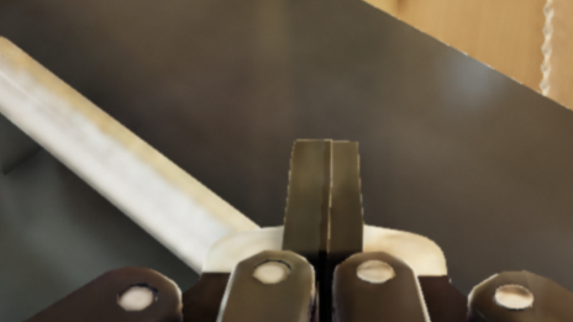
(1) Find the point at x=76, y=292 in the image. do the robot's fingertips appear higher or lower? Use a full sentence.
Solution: In the image, the robot's fingertips appear higher than the point at x=76, y=292.
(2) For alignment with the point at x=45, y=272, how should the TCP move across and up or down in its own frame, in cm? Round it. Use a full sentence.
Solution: Aligning the claw with the point at x=45, y=272 in the gripper's own frame takes 6 cm left and 4 cm down.
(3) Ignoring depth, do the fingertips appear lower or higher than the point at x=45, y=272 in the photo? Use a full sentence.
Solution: The fingertips are higher in the photo.
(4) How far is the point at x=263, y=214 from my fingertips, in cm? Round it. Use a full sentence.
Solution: From the fingertips, the distance to the point at x=263, y=214 comes to 5 cm.
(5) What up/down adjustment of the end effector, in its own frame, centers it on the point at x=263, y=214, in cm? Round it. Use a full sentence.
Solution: For the arm to point straight at the point at x=263, y=214, its up/down shift in the end effector's frame is 3 cm down.
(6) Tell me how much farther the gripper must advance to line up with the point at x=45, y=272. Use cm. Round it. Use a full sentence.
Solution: In the gripper's forward direction, the gap from the tips to the point at x=45, y=272 measures 2 cm.
